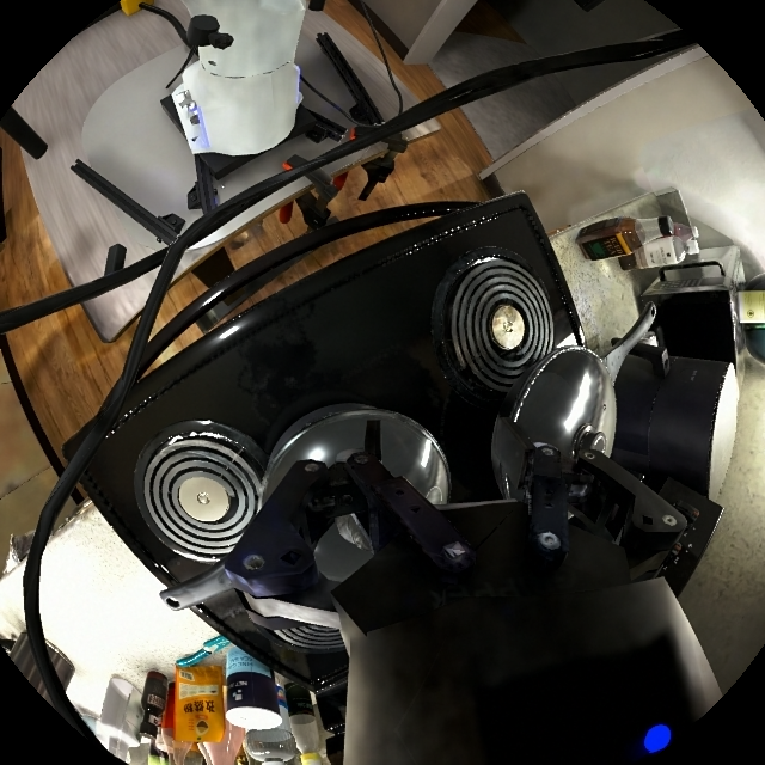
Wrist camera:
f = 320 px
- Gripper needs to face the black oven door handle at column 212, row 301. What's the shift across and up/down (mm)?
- Left by 247 mm; up by 65 mm
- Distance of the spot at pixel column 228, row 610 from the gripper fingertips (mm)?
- Approximately 412 mm
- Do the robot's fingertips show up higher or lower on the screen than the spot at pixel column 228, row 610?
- Higher
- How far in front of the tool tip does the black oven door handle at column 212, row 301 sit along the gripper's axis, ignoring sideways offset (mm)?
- Approximately 214 mm
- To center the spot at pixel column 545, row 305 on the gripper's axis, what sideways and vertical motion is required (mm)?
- Right by 217 mm; up by 56 mm
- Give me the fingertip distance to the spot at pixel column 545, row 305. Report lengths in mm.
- Approximately 374 mm
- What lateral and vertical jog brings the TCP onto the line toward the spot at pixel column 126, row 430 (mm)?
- Left by 321 mm; down by 60 mm
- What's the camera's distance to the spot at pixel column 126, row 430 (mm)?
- Approximately 277 mm
